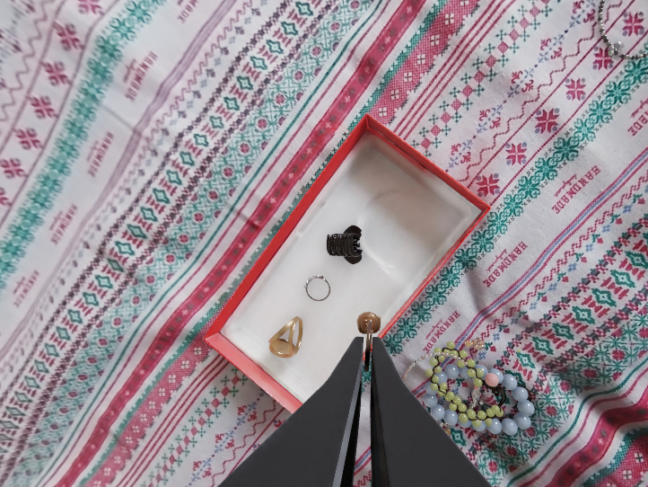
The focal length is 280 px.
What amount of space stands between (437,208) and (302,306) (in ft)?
0.392

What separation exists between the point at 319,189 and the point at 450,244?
92 mm

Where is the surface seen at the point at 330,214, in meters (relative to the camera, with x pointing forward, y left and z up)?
(0.201, -0.006, 0.021)

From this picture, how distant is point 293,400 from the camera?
192 mm

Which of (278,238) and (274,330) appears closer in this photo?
(278,238)

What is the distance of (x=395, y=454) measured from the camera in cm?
4.5

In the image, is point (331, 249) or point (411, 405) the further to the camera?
point (331, 249)

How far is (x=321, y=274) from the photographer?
0.665ft

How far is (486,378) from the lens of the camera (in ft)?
0.625

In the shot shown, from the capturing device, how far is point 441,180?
17.0cm

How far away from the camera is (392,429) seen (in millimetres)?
51

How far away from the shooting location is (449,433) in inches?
8.17

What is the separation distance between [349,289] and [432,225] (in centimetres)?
7.4

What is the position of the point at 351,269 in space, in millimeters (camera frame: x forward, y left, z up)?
(197, -20, -18)

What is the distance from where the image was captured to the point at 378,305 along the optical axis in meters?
0.192

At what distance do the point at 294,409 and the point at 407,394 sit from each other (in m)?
0.150

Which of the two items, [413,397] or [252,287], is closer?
[413,397]
